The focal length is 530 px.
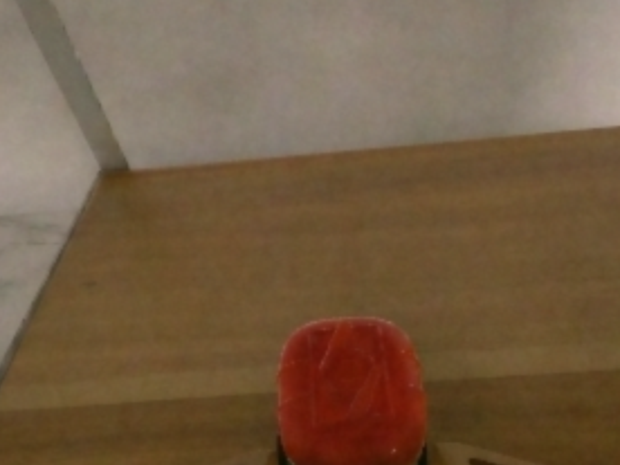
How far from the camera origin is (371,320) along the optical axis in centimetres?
9.4

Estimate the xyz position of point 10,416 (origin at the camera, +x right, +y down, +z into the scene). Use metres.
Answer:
(-0.081, 0.052, 0.143)

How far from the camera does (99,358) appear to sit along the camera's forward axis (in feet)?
0.51

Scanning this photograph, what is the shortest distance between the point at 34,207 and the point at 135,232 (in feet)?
1.22

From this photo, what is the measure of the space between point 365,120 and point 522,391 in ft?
1.18

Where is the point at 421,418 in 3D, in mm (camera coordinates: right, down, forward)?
(19, 31, 80)

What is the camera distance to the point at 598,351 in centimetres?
13.2

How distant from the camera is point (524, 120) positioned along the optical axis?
45.7 cm

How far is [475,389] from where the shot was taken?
0.421ft

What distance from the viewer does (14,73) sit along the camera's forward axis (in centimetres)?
44.7

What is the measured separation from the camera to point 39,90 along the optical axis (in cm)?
45.5

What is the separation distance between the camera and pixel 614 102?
0.45 meters

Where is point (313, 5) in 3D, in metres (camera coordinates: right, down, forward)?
(0.006, -0.151, 0.411)

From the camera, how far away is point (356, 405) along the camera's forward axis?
7.9 centimetres
